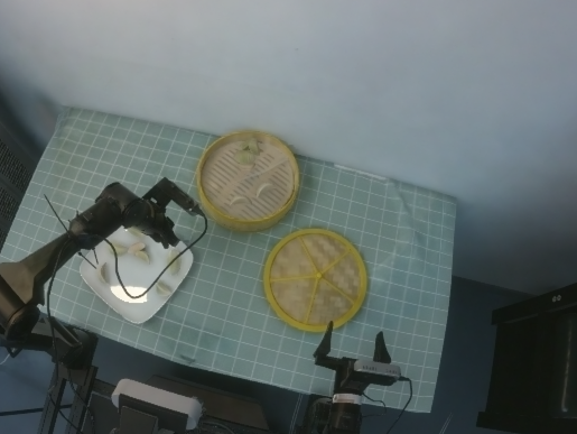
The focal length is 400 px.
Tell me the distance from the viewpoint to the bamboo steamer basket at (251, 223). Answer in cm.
94.3 cm
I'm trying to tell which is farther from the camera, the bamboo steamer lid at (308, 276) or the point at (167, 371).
the point at (167, 371)
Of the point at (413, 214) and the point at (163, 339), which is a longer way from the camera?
the point at (413, 214)
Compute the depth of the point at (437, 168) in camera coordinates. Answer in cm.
100.4 cm
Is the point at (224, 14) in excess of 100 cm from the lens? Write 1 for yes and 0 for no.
0
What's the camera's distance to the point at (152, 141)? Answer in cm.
106.3 cm
